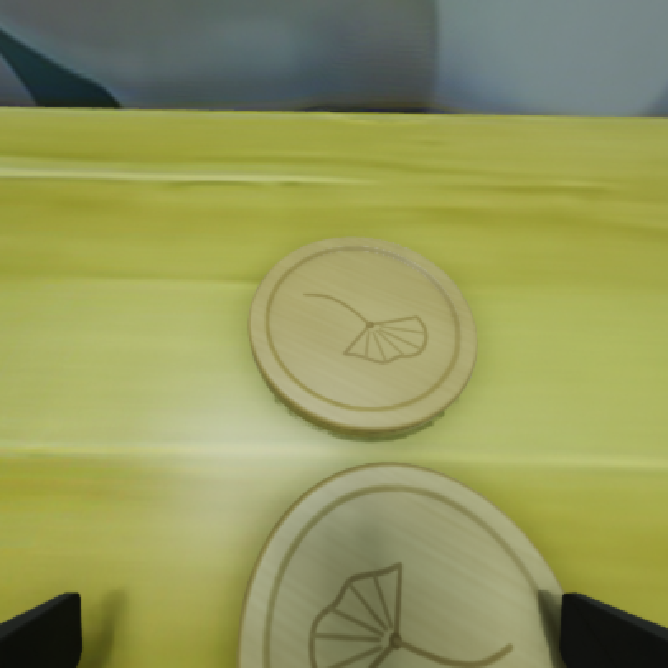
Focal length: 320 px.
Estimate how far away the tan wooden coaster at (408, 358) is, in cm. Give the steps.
Real size ≈ 7.4 cm
Edge pixels: (249, 337), (476, 337)
Size in the image = 476 - 249 = 227 px
Distance from the camera = focal length · real size / size in the image = 320 · 7.4 / 227 = 10.4 cm
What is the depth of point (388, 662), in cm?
6.8
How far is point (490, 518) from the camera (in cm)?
7.9
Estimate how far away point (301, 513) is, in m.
0.080
